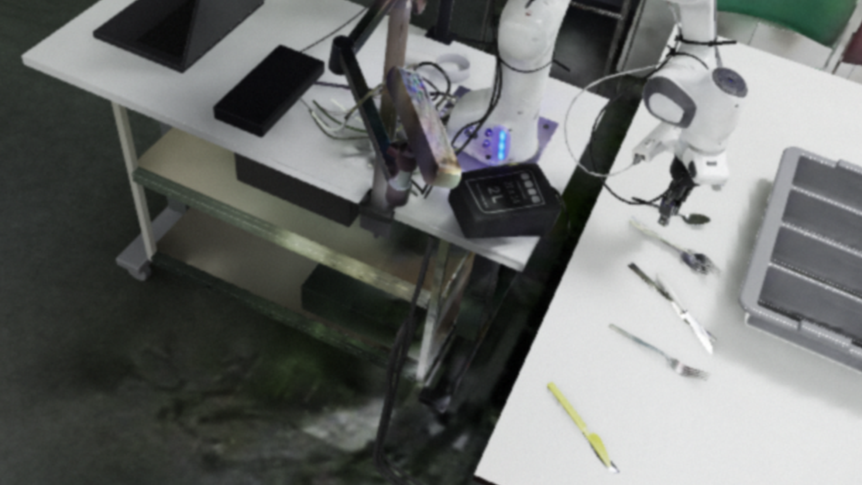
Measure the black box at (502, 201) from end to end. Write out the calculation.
True size ≈ 23.7 cm
Opposite edges: (450, 204), (562, 198)
Size in pixels = √((562 - 450)² + (204 - 198)²) = 112 px
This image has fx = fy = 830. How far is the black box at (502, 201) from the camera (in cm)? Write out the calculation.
Depth = focal length · true size / size in pixels = 830 · 23.7 / 112 = 175.6 cm
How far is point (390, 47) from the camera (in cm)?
139.1
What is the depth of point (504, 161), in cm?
179.8
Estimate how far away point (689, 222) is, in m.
1.81
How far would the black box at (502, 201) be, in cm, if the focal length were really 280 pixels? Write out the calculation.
Depth = focal length · true size / size in pixels = 280 · 23.7 / 112 = 59.2 cm
